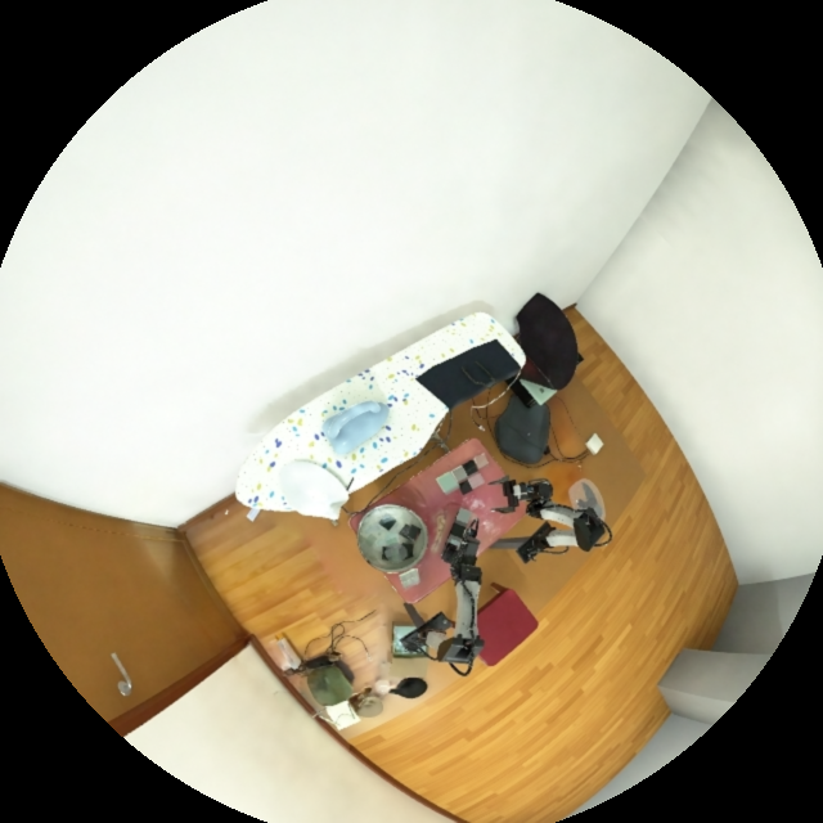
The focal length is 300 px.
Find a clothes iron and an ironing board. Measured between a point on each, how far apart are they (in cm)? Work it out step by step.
Clothes iron: pixel (358, 419), depth: about 90.2 cm
Ironing board: pixel (449, 356), depth: about 112.3 cm
Gap in the image plane: about 38.5 cm
Depth gap = 112.3 - 90.2 = 22.1 cm
Total distance = sqrt(gap in the image plane^2 + depth gap^2) = sqrt(38.5^2 + 22.1^2) = 44.4 cm
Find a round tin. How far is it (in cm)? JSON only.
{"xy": [421, 548], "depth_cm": 110.1}
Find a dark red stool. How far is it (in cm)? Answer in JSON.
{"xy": [493, 623], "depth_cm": 121.0}
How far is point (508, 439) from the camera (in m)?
1.960
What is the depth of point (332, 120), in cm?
36.6
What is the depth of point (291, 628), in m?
1.309
